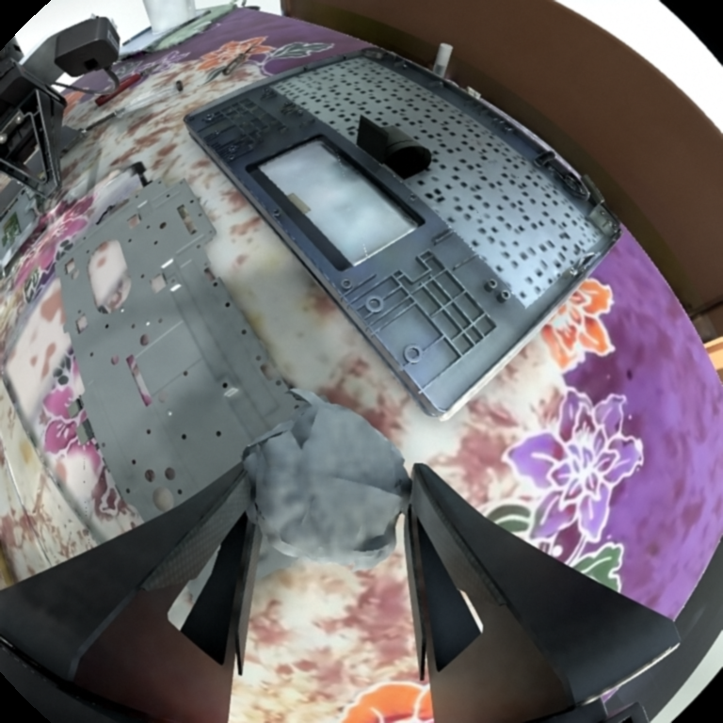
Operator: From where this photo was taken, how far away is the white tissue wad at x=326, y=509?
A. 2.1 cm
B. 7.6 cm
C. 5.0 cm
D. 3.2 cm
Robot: B. 7.6 cm
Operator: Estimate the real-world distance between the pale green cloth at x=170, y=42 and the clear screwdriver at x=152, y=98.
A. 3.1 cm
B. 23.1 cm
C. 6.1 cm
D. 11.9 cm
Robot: B. 23.1 cm
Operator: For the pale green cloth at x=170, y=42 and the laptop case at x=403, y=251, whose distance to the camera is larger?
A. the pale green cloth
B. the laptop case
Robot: A. the pale green cloth
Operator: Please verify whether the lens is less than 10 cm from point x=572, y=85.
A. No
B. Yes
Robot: A. No
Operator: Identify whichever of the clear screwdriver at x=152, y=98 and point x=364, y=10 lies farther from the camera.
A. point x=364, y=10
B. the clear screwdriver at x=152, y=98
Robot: A. point x=364, y=10
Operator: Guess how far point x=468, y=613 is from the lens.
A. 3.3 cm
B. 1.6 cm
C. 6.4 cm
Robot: C. 6.4 cm
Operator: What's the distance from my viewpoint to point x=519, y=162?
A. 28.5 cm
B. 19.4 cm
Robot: B. 19.4 cm
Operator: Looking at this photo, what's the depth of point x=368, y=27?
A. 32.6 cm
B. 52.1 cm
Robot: A. 32.6 cm
